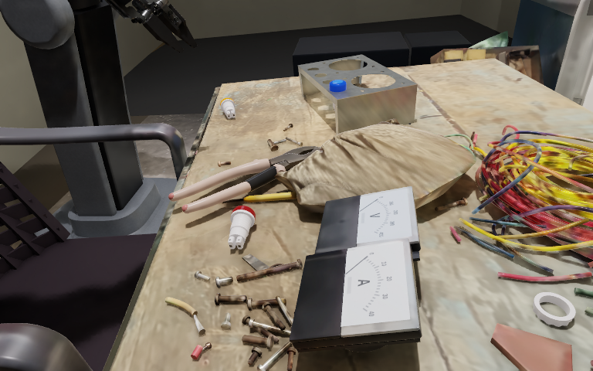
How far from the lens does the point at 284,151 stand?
0.59m

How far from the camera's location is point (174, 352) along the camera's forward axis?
1.026 feet

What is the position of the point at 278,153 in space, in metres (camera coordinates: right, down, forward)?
(-0.027, -0.048, 0.584)

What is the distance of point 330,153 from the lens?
449 millimetres

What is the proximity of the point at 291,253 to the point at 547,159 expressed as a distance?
312 mm

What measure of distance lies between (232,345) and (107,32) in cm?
94.3

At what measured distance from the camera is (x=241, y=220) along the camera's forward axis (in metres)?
0.42

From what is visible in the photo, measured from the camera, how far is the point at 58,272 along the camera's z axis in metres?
0.84

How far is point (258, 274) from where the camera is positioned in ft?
1.22

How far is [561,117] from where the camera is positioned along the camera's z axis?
0.61 meters

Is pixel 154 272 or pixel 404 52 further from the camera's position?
pixel 404 52

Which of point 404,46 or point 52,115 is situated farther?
point 404,46

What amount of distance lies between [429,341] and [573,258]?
0.17 metres

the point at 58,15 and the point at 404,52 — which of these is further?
the point at 404,52

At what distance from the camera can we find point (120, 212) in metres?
1.15

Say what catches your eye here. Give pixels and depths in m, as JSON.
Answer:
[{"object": "voltmeter", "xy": [394, 217], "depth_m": 0.348}, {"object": "ammeter", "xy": [364, 317], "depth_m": 0.264}, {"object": "white plastic lamp nut", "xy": [543, 296], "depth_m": 0.319}]

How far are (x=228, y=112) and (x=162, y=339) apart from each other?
1.496 feet

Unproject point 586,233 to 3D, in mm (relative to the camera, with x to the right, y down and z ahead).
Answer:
(260, 43, 348)
